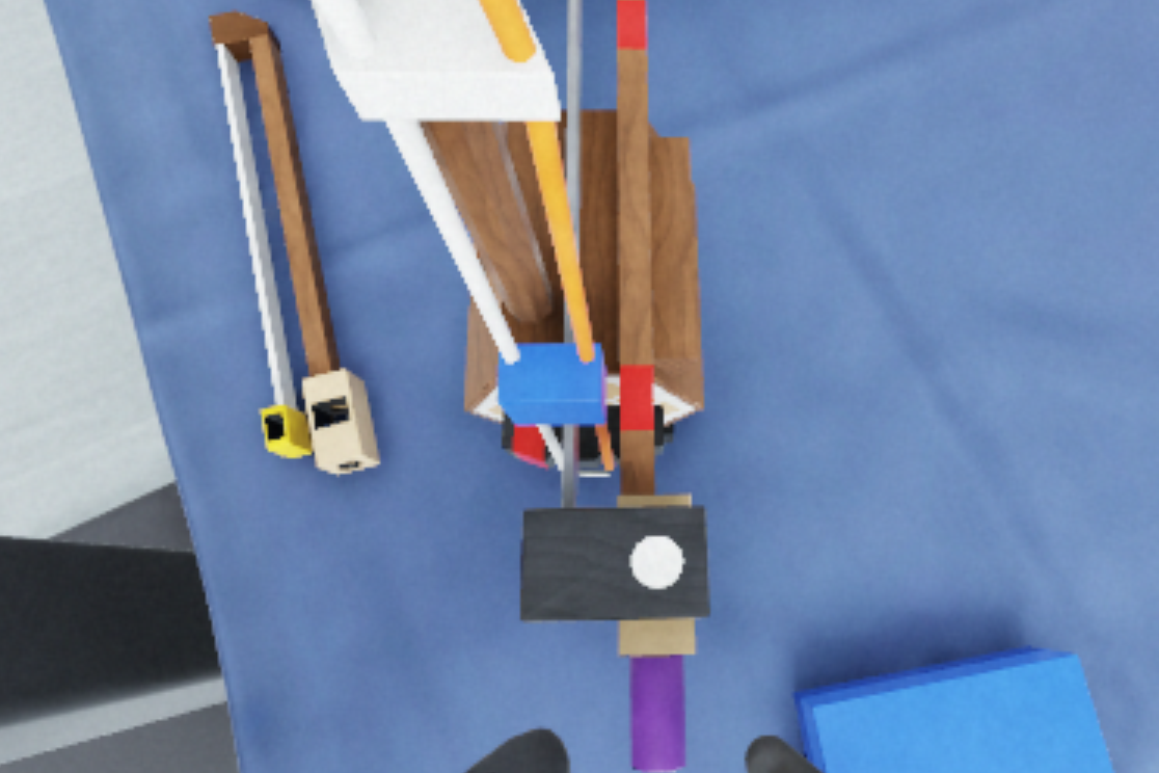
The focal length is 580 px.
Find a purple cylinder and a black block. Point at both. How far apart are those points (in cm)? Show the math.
Purple cylinder: at (655, 671), depth ≈ 13.6 cm
Black block: at (655, 540), depth ≈ 12.4 cm
Offset in the image plane ≈ 3.2 cm
Depth offset = 13.6 - 12.4 = 1.2 cm
Total distance = √(offset in the image plane² + depth offset²) = √(3.2² + 1.2²) = 3.4 cm
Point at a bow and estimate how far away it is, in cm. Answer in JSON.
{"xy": [325, 397], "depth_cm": 23.3}
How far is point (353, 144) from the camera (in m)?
0.275
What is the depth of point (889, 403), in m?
0.257
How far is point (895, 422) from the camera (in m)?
0.255
